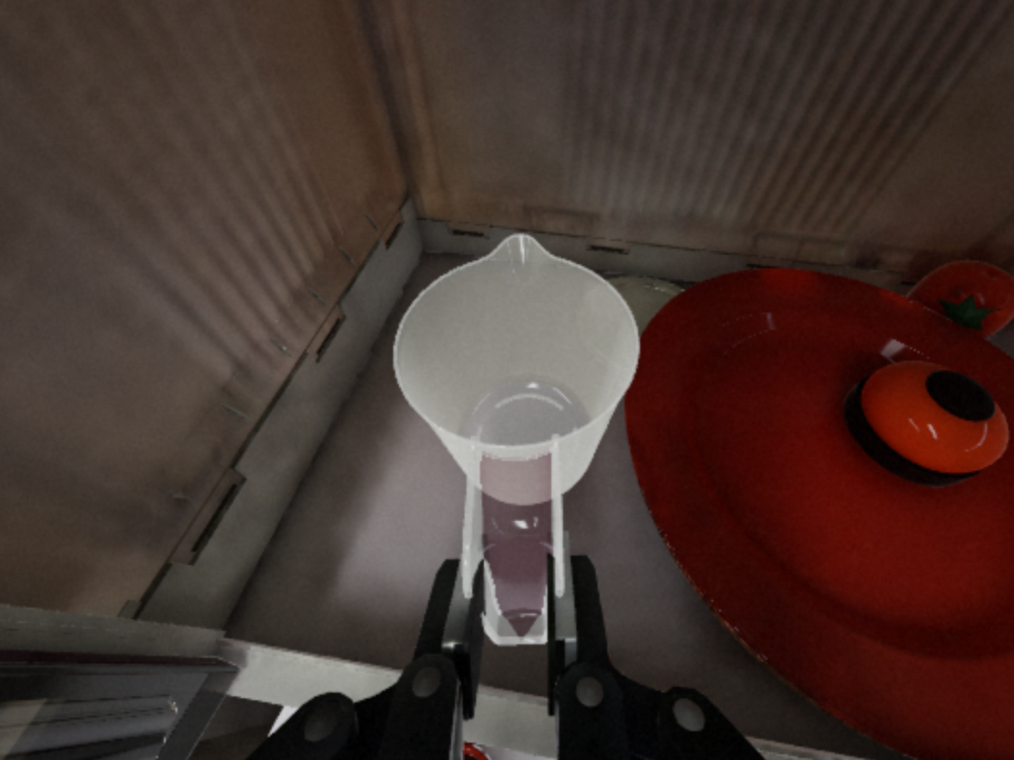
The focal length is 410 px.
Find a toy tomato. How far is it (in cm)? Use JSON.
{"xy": [970, 292], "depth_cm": 26.4}
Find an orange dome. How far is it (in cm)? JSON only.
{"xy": [957, 411], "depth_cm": 20.2}
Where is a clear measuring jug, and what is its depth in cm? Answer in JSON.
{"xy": [507, 352], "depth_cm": 20.4}
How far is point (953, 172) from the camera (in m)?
0.256
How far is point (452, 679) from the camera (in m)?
0.081
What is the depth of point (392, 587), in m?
0.195
